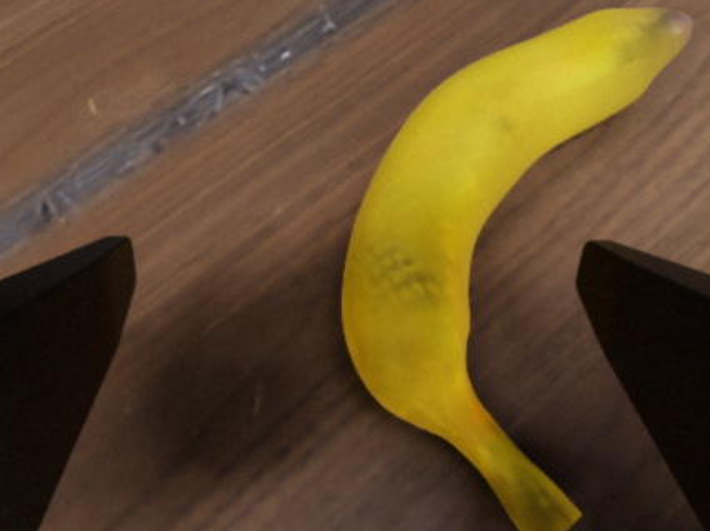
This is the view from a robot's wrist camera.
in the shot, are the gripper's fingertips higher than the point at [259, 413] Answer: yes
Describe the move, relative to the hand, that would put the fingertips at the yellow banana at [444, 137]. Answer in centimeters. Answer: 2.9cm to the right, then 0.9cm up, then 5.9cm forward
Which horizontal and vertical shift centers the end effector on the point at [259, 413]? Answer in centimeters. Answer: 2.4cm to the left, then 6.6cm down
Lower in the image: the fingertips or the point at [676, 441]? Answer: the point at [676, 441]
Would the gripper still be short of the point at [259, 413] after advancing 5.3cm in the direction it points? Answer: no
